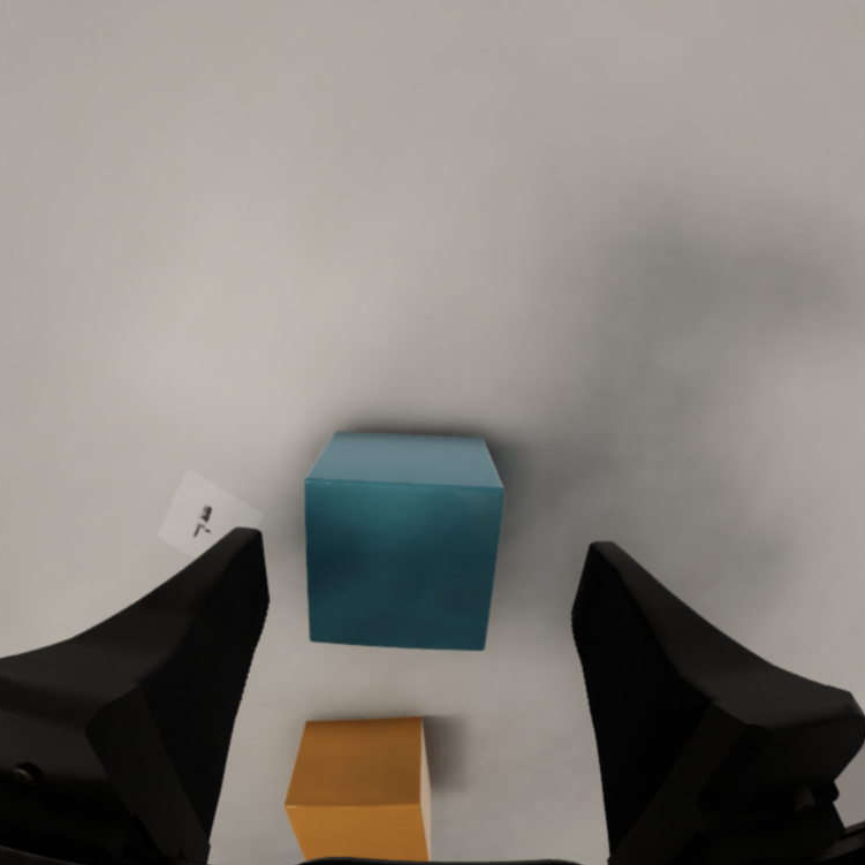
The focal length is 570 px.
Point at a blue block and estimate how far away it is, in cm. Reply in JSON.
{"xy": [392, 558], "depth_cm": 11.8}
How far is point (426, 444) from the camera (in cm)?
14.3
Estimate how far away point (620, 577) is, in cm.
10.0
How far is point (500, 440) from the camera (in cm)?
15.1
